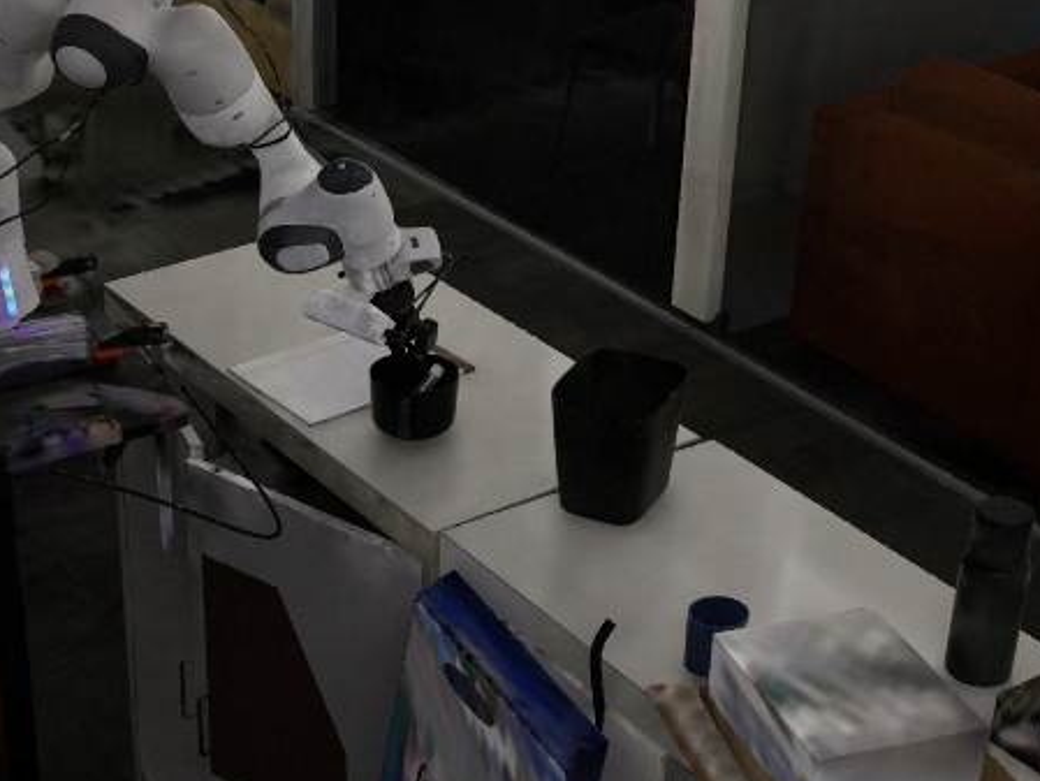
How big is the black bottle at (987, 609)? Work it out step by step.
True size ≈ 22.5 cm
Opposite edges: (974, 685), (1008, 498)
Size in pixels = √((1008 − 974)² + (685 − 498)²) = 190 px
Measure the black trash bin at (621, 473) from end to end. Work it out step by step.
True size ≈ 24.3 cm
Opposite edges: (594, 521), (625, 350)
Size in pixels = √((625 − 594)² + (521 − 350)²) = 174 px
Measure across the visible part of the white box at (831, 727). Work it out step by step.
True size ≈ 22.6 cm
Opposite edges: (748, 745), (963, 700)
Size in pixels = √((963 − 748)² + (745 − 700)²) = 220 px
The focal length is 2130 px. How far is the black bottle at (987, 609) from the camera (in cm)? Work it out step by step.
Distance = focal length × true size / size in pixels = 2130 × 22.5 / 190 = 252.2 cm
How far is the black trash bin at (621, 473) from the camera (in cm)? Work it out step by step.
Distance = focal length × true size / size in pixels = 2130 × 24.3 / 174 = 297.5 cm
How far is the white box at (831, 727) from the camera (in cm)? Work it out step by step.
Distance = focal length × true size / size in pixels = 2130 × 22.6 / 220 = 218.8 cm
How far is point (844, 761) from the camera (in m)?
2.16
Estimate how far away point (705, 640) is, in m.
2.45
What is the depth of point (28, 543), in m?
4.76
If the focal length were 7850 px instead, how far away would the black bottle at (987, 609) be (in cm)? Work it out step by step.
Distance = focal length × true size / size in pixels = 7850 × 22.5 / 190 = 929.6 cm
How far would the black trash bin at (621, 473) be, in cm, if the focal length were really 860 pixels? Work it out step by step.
Distance = focal length × true size / size in pixels = 860 × 24.3 / 174 = 120.1 cm
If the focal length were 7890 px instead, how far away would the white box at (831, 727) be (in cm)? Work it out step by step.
Distance = focal length × true size / size in pixels = 7890 × 22.6 / 220 = 810.5 cm
